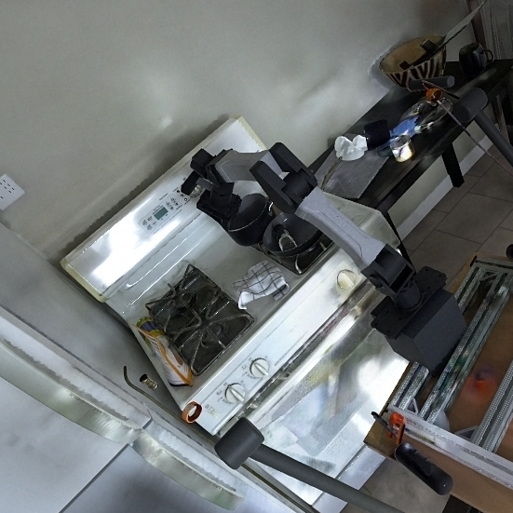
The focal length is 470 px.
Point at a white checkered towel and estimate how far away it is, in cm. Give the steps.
Pixel: (272, 279)
Opposite edges: (235, 295), (282, 274)
Size in the image = sqrt((282 - 235)^2 + (295 - 274)^2) = 51 px
Real size: about 14.2 cm
Distance = focal length * real size / size in the image = 470 * 14.2 / 51 = 130.9 cm
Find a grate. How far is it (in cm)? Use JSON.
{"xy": [244, 330], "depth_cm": 126.4}
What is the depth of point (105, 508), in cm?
103.2
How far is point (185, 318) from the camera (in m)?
1.466
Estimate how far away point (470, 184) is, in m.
2.637
